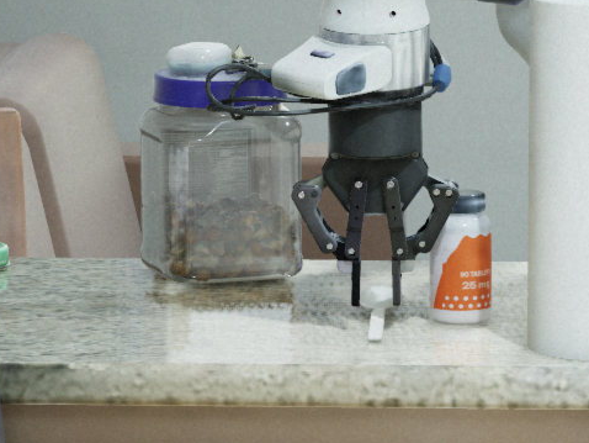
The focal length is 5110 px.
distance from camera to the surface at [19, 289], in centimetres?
431
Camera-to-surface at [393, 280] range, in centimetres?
409
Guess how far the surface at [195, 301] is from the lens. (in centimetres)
425
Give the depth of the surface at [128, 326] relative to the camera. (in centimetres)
414
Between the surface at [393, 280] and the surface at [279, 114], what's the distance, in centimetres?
19
